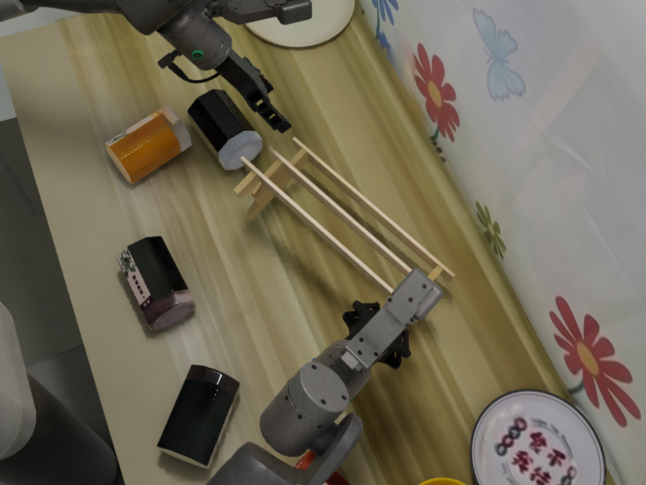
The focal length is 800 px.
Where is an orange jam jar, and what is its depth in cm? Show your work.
Location: (144, 158)
Edges: (116, 165), (171, 130)
Apparent size = sqrt((171 - 116)^2 + (165 - 130)^2) = 65 px
Real size: about 10.5 cm
Depth = focal length * real size / apparent size = 800 * 10.5 / 65 = 129.2 cm
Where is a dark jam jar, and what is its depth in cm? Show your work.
Location: (202, 404)
Edges: (181, 460), (211, 385)
Apparent size = sqrt((211 - 181)^2 + (460 - 385)^2) = 81 px
Real size: about 10.1 cm
Depth = focal length * real size / apparent size = 800 * 10.1 / 81 = 99.8 cm
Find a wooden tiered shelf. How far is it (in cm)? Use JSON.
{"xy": [273, 181], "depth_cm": 114.2}
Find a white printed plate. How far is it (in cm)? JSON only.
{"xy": [516, 457], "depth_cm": 107.1}
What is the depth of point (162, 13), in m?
0.891
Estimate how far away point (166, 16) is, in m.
0.897
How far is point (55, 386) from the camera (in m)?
1.568
